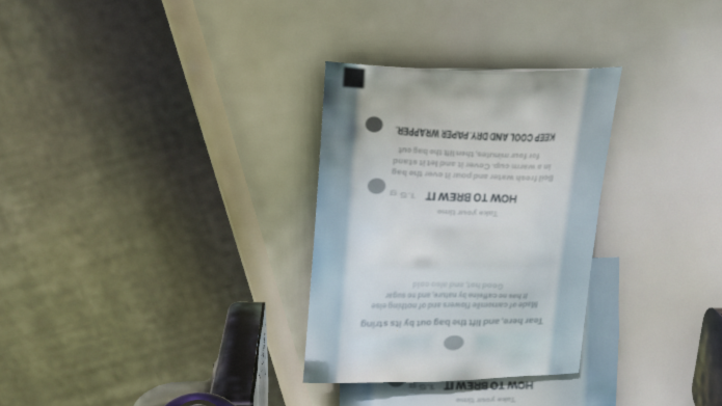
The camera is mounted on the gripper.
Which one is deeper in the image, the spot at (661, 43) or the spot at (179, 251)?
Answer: The spot at (179, 251)
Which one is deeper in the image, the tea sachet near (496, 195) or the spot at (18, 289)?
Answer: The spot at (18, 289)
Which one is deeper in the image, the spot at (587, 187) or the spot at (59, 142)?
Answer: The spot at (59, 142)
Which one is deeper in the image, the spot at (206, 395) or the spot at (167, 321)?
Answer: The spot at (167, 321)
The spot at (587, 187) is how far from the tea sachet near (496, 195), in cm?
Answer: 2.2 centimetres
